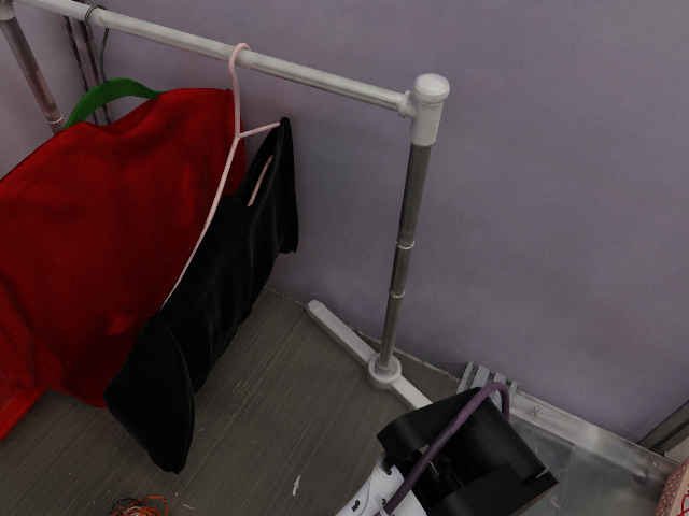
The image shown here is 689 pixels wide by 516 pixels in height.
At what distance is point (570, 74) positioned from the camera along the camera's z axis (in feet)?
1.850

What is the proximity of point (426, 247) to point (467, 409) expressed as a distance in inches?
17.73

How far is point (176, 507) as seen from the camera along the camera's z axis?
0.748 meters

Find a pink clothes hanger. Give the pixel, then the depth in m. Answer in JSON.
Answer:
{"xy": [235, 86], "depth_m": 0.527}

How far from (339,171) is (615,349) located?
47.3 cm

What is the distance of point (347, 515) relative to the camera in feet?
1.302

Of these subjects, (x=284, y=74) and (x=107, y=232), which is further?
(x=107, y=232)

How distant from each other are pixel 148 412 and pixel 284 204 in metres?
0.380

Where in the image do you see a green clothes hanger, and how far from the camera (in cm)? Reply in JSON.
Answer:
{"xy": [124, 87], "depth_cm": 61.1}

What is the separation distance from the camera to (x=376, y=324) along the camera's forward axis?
100.5cm

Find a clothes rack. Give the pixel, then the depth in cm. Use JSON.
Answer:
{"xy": [430, 109], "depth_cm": 46.4}

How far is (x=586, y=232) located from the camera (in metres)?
0.679

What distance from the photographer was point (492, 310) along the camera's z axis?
84.4 cm

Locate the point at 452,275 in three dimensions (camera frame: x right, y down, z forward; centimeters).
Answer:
(16.5, 2.7, 83.3)

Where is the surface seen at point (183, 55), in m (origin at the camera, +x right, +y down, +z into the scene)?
(-0.230, -0.290, 0.781)

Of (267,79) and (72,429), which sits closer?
(267,79)

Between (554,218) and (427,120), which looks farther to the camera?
(554,218)

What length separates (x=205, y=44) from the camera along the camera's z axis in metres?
0.513

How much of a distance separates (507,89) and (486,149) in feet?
0.270

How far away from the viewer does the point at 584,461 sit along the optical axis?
0.845 metres
